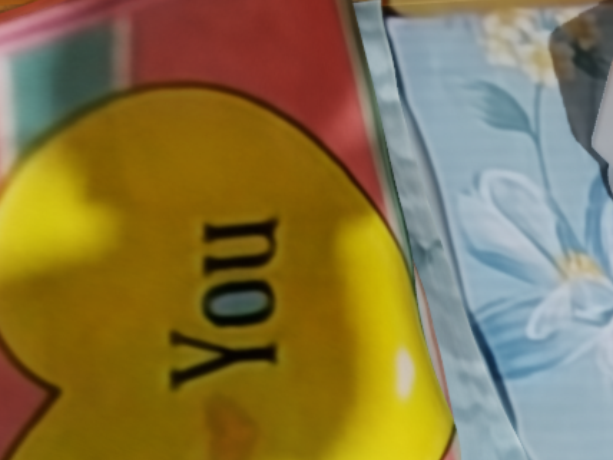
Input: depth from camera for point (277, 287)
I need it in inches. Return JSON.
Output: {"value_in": 15.4}
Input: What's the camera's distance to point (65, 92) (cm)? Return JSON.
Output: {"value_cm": 41.3}
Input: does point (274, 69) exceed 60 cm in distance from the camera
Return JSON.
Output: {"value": false}
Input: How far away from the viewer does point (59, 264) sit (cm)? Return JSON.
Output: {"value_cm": 41.1}
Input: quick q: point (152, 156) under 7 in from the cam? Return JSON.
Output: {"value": false}
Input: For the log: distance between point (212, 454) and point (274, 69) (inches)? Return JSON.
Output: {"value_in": 7.8}
